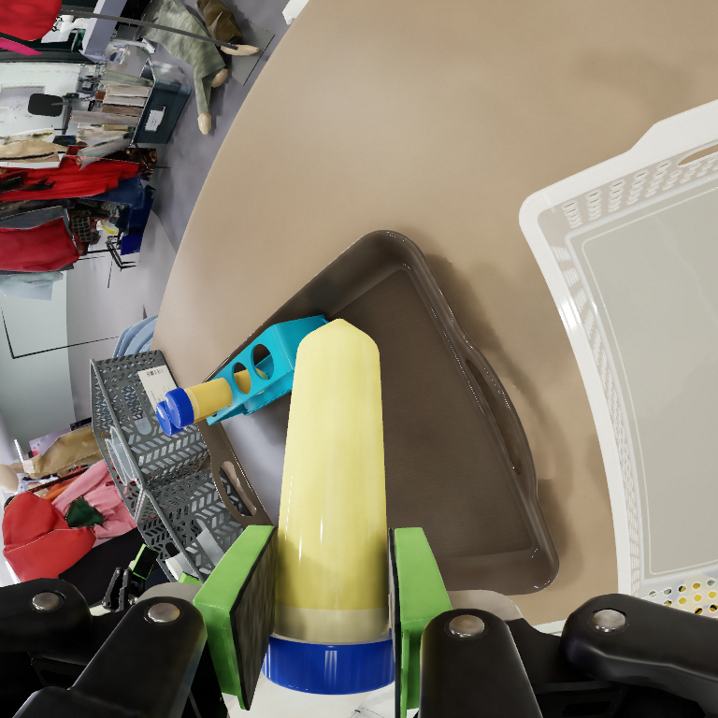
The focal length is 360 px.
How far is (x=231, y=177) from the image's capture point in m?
0.337

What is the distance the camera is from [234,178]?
33.4 cm

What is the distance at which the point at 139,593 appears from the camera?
292 millimetres

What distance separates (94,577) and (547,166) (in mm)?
1811

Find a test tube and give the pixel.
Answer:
(216,391)

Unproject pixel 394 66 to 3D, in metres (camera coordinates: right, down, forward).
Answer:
(0.027, -0.219, 0.203)

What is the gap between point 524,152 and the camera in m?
0.175

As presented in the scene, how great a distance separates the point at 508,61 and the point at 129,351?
4.528 ft

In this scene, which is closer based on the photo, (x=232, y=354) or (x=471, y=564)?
(x=471, y=564)

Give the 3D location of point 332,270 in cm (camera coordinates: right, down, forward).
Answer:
(-1.9, -6.4, 25.1)

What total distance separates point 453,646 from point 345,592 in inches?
1.54

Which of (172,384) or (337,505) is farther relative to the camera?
(172,384)

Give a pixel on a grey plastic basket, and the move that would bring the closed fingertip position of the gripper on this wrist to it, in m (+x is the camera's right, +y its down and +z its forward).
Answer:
[182,465], offset (-0.253, 0.105, 0.389)

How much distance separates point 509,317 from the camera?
0.688 feet

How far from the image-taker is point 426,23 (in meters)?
0.177

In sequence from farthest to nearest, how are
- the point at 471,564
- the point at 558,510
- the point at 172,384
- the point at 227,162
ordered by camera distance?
the point at 172,384, the point at 227,162, the point at 471,564, the point at 558,510

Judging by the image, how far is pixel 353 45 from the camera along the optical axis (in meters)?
0.215

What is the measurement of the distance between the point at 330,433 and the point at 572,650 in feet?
0.228

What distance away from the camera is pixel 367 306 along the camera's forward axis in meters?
0.267
